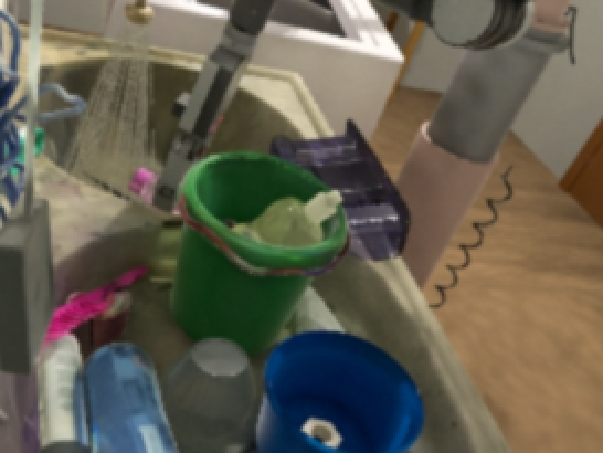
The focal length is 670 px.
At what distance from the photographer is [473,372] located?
2.153 metres

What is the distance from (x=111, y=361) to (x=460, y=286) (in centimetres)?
203.3

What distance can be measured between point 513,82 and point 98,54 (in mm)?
736

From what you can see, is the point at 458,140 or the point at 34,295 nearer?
the point at 34,295

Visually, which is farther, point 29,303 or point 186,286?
point 186,286

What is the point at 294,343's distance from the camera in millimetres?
693

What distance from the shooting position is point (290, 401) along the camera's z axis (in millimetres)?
748

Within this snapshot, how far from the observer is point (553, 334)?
2470 mm

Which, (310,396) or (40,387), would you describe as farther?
(310,396)

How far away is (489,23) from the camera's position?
2.590ft

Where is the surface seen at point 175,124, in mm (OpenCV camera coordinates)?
(-254, -201, 1346)

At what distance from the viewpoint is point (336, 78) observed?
1.603 m

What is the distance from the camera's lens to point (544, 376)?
7.389 ft

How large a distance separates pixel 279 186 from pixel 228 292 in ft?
0.594

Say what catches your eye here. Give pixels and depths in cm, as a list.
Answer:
- translucent grey container (188, 394): 67.0 cm
- blue plastic basin (354, 390): 74.4 cm

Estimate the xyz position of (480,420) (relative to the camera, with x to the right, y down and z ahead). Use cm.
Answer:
(20.0, 22.1, 76.4)

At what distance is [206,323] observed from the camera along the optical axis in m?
0.793

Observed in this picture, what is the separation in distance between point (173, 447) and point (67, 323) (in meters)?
0.197
